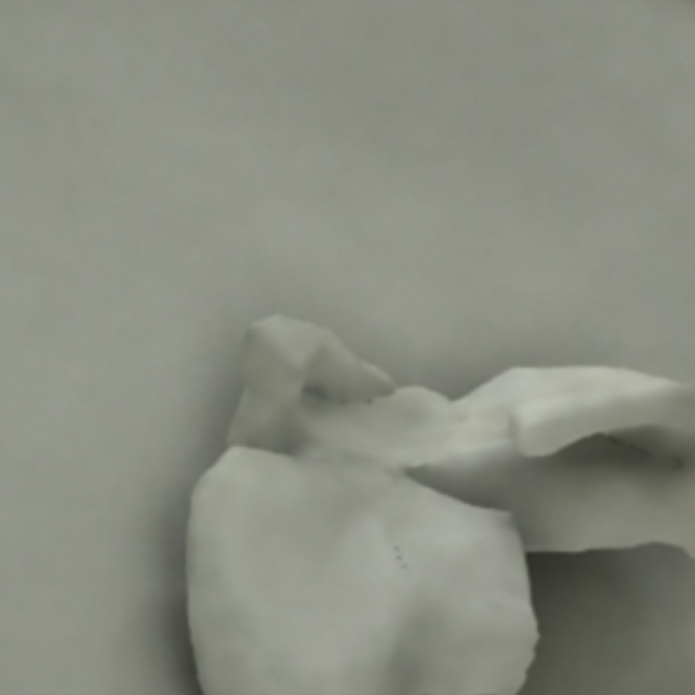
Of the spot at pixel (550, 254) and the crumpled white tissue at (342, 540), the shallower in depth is the crumpled white tissue at (342, 540).
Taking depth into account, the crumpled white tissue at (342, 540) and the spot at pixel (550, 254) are 0.104 metres apart.
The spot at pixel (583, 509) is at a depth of 0.269 metres.
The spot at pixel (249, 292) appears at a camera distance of 0.299 metres.
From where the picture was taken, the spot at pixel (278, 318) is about 0.272 metres away.
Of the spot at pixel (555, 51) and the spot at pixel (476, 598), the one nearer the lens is the spot at pixel (476, 598).
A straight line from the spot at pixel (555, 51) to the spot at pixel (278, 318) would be 0.133 metres long.
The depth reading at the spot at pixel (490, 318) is 0.321 metres.
